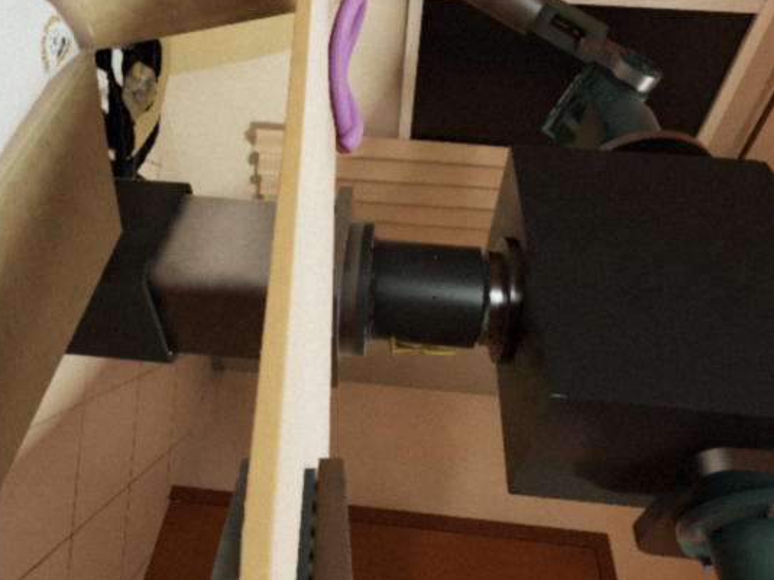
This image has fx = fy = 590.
Only counting the approach direction, the purple loop band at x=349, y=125 is forward of the fingertip plane by 13 cm.
Laterally, the purple loop band lies away from the gripper tips by 1 cm to the right.
